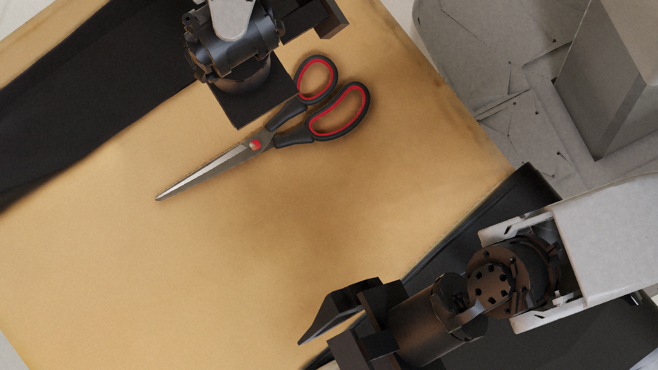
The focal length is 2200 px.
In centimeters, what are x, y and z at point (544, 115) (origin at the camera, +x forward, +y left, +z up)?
(285.1, -28.0, 9.1)

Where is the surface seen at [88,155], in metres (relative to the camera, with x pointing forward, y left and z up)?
(2.151, 0.235, 0.029)

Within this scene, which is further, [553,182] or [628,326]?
[553,182]

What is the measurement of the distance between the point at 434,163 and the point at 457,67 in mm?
731

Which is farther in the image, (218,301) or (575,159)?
(575,159)

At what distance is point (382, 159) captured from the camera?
7.052ft

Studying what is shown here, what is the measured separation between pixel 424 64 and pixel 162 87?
10.18 inches

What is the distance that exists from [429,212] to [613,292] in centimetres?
35.5

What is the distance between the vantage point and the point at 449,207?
214.1 cm

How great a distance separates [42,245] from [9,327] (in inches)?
3.36

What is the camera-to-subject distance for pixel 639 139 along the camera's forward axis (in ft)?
9.34

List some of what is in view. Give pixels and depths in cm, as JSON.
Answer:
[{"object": "scissors", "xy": [204, 173], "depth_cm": 214.1}]

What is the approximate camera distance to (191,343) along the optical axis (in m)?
2.12

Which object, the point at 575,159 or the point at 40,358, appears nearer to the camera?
the point at 40,358

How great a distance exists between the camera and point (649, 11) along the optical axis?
2.17 meters

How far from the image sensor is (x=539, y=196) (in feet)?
7.01

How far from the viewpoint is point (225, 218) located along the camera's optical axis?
7.019 feet

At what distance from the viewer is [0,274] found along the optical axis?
213.0cm
